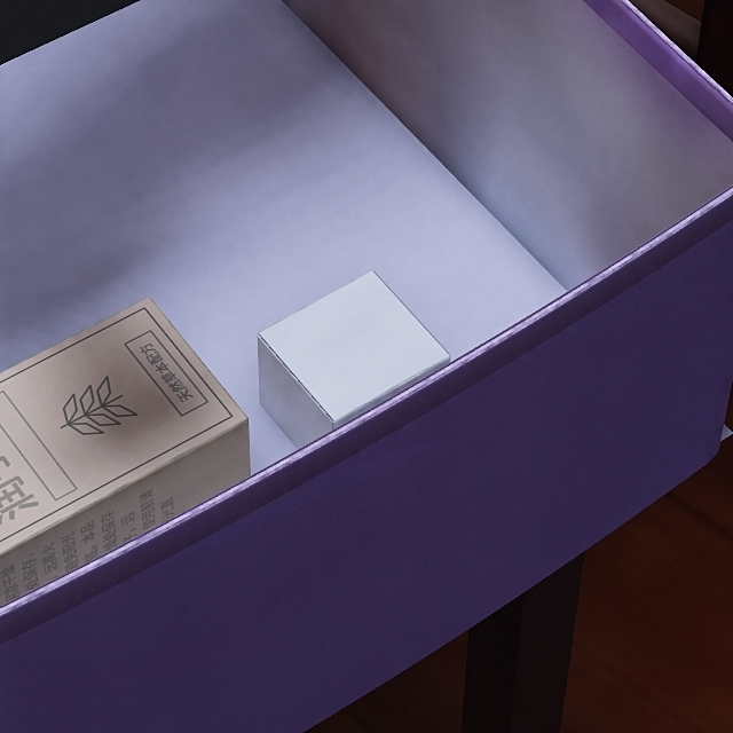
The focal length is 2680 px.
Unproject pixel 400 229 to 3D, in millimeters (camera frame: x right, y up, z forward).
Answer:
(10, 41, 811)

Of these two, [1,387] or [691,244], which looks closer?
[691,244]

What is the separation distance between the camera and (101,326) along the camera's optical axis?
72.5cm

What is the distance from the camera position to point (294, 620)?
2.182 ft

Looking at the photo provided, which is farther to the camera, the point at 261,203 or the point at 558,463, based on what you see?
the point at 261,203

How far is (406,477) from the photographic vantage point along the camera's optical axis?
64.9 cm

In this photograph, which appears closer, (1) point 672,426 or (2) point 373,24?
(1) point 672,426

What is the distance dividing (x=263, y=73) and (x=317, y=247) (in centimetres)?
7.3

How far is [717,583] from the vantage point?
1.317 m

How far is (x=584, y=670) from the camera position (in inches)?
50.63

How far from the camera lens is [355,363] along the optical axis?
73.8 centimetres

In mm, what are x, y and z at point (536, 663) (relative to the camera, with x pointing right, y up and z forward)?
(55, -97, 873)

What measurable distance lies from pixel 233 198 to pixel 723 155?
7.19 inches

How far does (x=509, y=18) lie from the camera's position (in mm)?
752

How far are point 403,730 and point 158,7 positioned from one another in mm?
499

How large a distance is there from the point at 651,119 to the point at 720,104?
0.118 feet

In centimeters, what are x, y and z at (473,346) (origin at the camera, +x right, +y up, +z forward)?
(3.1, 0.6, 78.5)

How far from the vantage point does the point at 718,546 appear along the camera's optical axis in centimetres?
132.9

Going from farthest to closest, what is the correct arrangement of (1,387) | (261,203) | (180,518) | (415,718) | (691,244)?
(415,718), (261,203), (1,387), (691,244), (180,518)

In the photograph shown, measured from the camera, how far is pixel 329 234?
810 millimetres

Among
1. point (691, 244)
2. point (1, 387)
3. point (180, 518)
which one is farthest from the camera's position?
point (1, 387)

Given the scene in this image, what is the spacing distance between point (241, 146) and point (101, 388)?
0.143m

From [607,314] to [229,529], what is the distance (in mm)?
112
